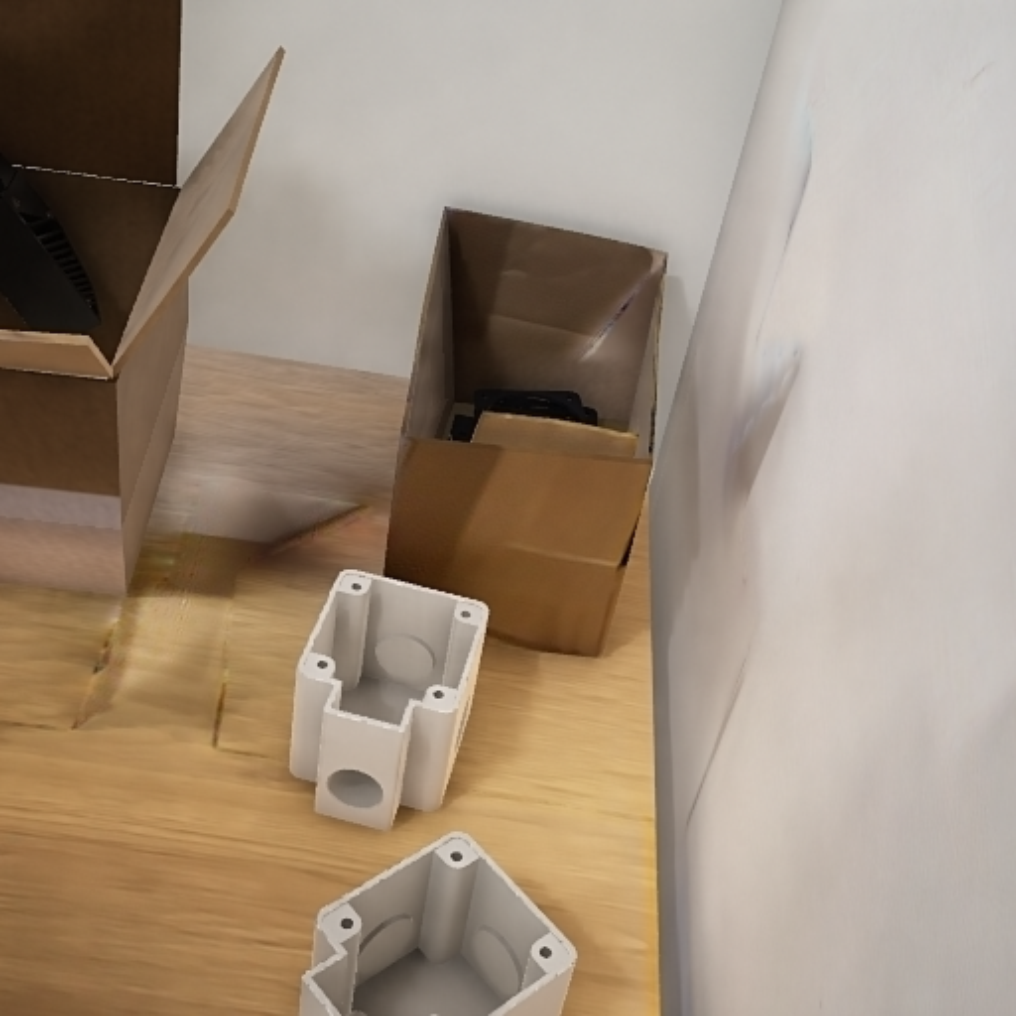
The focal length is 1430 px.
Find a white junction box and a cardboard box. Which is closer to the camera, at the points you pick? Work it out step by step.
White junction box: at (366, 705), depth ≈ 53.6 cm
Cardboard box: at (495, 278), depth ≈ 65.4 cm
Depths: 53.6 < 65.4
Closer to the camera: white junction box
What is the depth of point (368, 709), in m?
0.534
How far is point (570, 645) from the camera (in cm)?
57.1
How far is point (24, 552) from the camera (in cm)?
52.8
